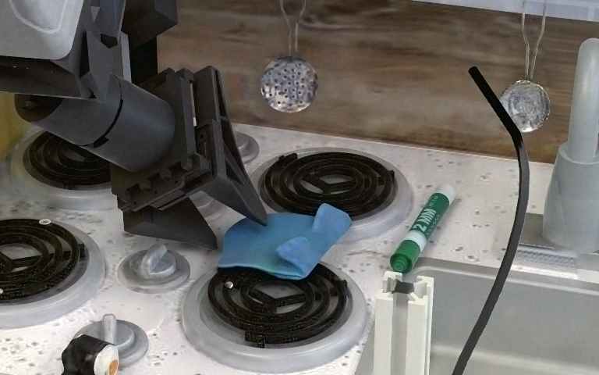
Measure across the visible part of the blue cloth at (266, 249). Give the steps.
Real span ≈ 9.5 cm
Opposite edges: (220, 258), (341, 236)
Span in the image = √((341 − 220)² + (258 − 236)²) = 123 px
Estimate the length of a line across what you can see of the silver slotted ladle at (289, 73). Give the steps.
Real span ≈ 7.9 cm
Opposite edges: (289, 19), (289, 112)
Span in the image = 112 − 19 = 93 px
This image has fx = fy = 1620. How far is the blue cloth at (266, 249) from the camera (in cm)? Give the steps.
Distance = focal length × real span / span in the image = 1620 × 9.5 / 123 = 125.1 cm
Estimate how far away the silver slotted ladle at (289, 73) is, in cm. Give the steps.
Distance = focal length × real span / span in the image = 1620 × 7.9 / 93 = 137.6 cm
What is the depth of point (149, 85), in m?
1.191
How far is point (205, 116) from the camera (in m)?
1.177
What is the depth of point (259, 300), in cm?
117.2
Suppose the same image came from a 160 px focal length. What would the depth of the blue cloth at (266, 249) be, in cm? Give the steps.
Distance = focal length × real span / span in the image = 160 × 9.5 / 123 = 12.4 cm
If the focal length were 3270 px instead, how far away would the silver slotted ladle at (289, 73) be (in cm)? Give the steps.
Distance = focal length × real span / span in the image = 3270 × 7.9 / 93 = 277.8 cm
